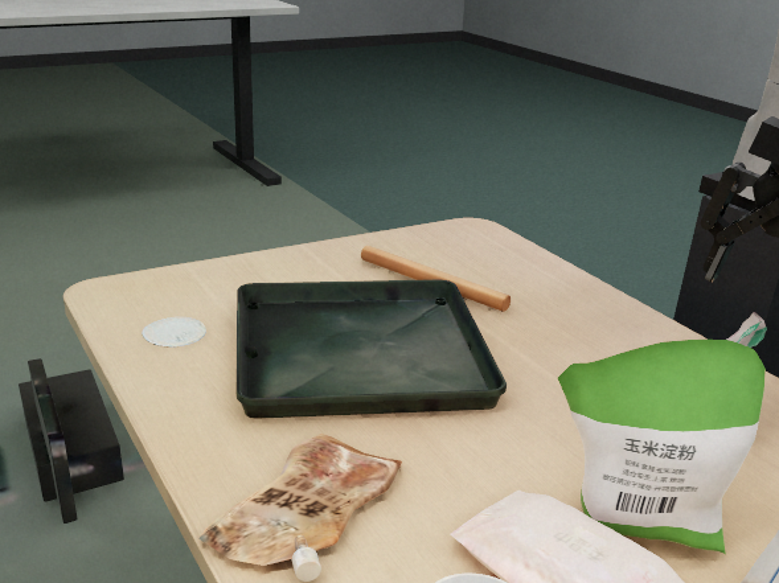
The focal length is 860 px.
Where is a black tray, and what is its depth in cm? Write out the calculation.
Position in the image: (286, 368)
Edges: (236, 351), (486, 344)
Span in the image = √((486 − 236)² + (351 − 344)²) = 250 px
True span ≈ 28.9 cm
Distance = focal length × true span / span in the image = 860 × 28.9 / 250 = 99.4 cm
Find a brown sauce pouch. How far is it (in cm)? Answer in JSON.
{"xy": [310, 501], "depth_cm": 74.7}
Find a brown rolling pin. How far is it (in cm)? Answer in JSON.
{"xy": [479, 291], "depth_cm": 114.0}
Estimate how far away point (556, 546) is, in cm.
68.4
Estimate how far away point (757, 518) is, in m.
0.780
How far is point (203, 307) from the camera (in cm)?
111.3
